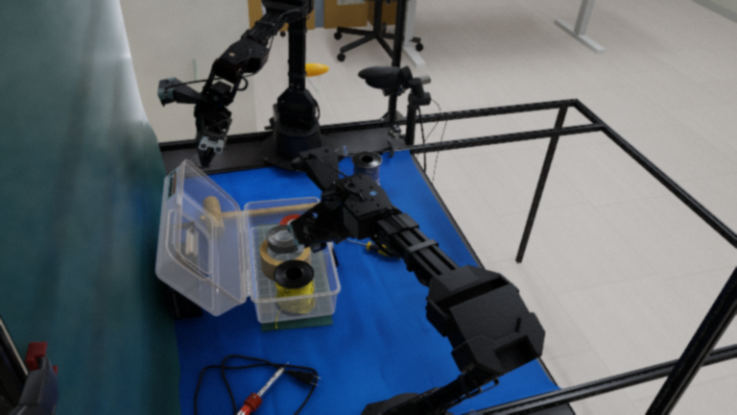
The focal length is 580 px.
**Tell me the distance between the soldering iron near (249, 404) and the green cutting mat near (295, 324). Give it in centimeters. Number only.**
21.0

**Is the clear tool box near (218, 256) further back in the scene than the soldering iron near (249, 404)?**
yes

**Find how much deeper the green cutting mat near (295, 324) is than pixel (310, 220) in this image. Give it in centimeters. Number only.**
21.9

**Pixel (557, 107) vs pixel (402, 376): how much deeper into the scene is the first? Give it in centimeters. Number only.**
87.5

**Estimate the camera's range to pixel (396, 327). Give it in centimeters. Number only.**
119.8

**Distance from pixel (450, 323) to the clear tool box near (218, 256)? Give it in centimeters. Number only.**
77.3

